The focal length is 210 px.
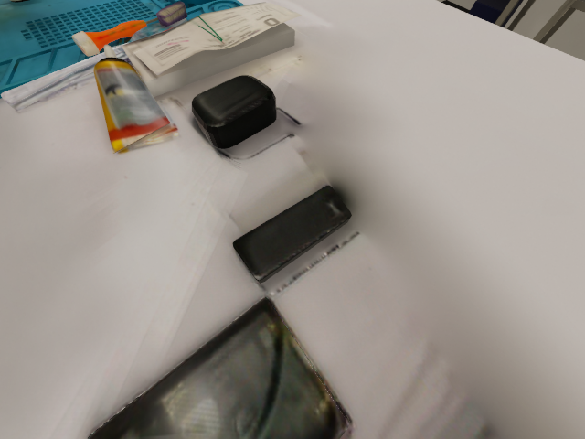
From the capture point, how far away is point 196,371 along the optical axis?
0.325 ft

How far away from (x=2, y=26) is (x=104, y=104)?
20.5 cm

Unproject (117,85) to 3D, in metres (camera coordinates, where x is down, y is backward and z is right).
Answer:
(-0.106, -0.168, -0.138)

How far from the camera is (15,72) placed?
0.634ft

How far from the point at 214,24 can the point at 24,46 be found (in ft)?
0.61

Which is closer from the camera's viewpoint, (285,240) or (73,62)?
(285,240)

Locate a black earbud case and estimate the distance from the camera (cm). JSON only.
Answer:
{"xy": [234, 108], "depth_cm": 15.1}

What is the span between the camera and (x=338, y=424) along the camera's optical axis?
0.09 m

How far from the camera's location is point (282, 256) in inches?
4.61

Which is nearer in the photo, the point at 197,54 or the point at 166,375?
the point at 166,375

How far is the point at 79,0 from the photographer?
258 millimetres

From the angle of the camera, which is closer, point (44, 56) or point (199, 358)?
point (199, 358)

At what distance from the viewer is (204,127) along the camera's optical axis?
0.497 ft

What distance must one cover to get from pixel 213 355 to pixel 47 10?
414mm

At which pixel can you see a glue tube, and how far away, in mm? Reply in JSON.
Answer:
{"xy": [125, 109], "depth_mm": 166}

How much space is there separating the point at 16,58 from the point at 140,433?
0.32 meters

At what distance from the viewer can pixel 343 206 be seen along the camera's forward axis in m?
0.13

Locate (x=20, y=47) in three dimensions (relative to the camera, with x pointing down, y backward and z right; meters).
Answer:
(-0.170, -0.211, -0.266)

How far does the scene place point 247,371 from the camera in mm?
99

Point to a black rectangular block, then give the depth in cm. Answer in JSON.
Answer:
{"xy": [303, 221], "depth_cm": 12.5}
